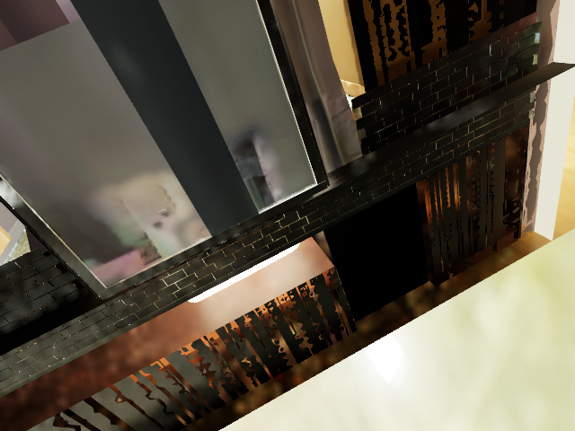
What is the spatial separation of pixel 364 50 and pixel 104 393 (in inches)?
81.05

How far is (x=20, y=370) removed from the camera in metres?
1.536

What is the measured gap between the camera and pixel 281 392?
2.081 metres

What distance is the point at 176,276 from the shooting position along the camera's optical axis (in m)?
1.583

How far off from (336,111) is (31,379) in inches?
72.80

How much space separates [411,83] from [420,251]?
43.06 inches

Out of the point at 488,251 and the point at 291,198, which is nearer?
the point at 291,198

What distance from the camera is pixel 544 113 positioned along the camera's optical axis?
6.236 feet

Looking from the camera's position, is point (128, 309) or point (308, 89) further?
point (128, 309)

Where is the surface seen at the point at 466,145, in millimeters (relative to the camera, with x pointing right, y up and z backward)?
(950, 369, -1816)

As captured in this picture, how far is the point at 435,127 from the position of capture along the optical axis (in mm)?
1617

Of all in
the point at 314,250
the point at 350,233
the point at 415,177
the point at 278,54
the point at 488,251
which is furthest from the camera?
the point at 488,251

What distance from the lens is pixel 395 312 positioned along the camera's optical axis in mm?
2260

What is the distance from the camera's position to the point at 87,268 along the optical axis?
128.5 centimetres

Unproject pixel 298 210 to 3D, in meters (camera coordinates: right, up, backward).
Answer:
(0.054, 0.024, -1.646)

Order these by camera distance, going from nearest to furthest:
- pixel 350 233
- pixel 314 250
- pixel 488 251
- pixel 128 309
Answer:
pixel 128 309, pixel 350 233, pixel 314 250, pixel 488 251

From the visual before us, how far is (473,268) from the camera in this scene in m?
2.324

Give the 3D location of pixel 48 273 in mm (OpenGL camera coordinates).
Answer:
(-957, -233, -1376)

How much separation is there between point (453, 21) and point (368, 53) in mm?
414

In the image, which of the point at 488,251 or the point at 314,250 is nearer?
the point at 314,250

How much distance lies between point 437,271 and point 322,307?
0.816 meters

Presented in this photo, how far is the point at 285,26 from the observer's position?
1.312 metres

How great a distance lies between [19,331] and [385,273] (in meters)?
1.893
